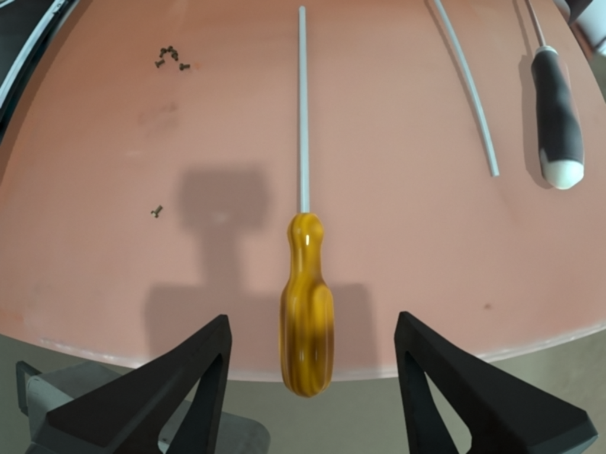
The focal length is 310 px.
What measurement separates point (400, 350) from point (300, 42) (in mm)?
174

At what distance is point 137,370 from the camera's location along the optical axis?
0.063 m

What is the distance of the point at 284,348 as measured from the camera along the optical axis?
0.127m

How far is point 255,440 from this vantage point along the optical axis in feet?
1.562

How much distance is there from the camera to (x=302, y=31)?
16.8 centimetres

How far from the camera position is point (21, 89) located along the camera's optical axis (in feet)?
0.520

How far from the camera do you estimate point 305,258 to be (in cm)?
13.3

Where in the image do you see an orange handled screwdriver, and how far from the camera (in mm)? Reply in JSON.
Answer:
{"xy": [297, 318], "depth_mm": 124}

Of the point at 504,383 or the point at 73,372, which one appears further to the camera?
the point at 73,372

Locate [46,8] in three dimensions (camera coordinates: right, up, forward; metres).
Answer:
(-0.237, 0.202, 0.163)

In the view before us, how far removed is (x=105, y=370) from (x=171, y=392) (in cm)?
71.2

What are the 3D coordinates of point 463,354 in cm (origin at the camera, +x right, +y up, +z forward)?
(4.1, -3.3, 6.8)

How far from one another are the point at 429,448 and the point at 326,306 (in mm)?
72

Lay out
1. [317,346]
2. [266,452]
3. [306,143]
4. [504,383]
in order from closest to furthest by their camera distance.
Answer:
[504,383]
[317,346]
[306,143]
[266,452]

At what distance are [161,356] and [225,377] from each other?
36 mm

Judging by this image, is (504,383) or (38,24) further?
(38,24)

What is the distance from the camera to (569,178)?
0.129 meters

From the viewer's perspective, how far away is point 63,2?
16.2 cm
